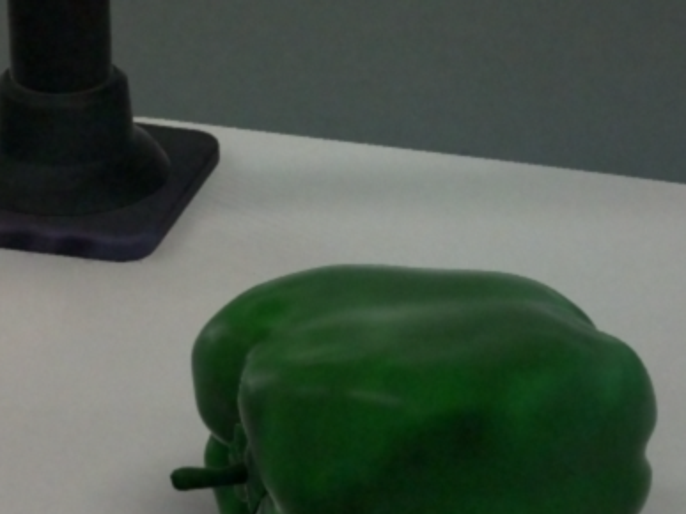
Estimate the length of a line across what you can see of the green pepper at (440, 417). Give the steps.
Real span ≈ 9.3 cm
Edge pixels: (212, 494), (636, 353)
Span in pixels = √((636 − 212)² + (494 − 353)²) = 447 px
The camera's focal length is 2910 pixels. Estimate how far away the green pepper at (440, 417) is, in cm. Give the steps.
Depth = focal length × real span ÷ span in pixels = 2910 × 9.3 ÷ 447 = 60.5 cm
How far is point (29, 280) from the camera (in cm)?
73.9
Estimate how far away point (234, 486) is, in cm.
60.5
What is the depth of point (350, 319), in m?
0.59
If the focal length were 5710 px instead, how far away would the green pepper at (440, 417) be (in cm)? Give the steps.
Depth = focal length × real span ÷ span in pixels = 5710 × 9.3 ÷ 447 = 118.8 cm
